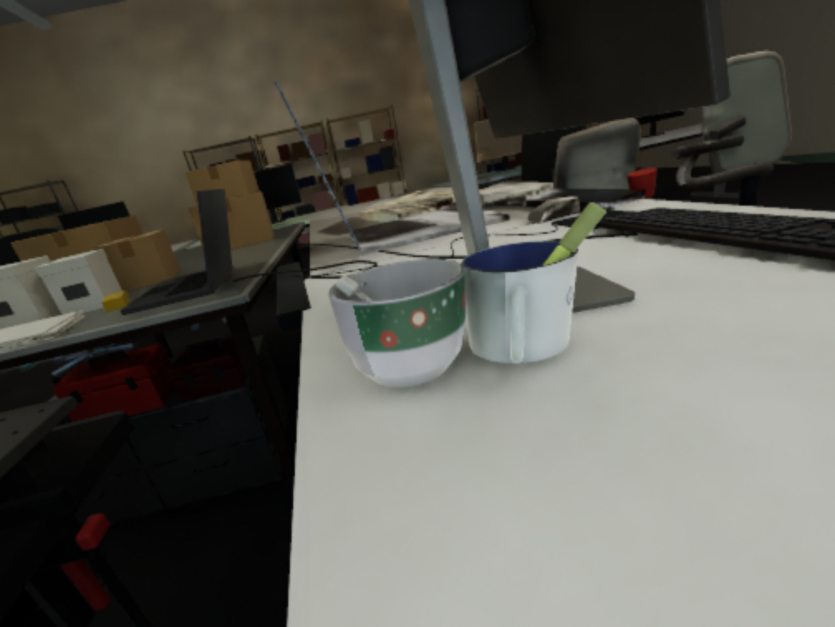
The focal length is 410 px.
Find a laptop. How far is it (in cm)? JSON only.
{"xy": [408, 229], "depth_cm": 116.1}
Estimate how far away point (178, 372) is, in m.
1.376
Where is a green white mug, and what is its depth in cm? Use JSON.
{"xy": [388, 339], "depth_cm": 35.5}
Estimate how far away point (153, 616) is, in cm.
119.9
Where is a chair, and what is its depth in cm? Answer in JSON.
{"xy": [757, 135], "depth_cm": 115.7}
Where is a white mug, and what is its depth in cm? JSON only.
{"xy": [509, 301], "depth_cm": 36.3}
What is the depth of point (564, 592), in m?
0.195
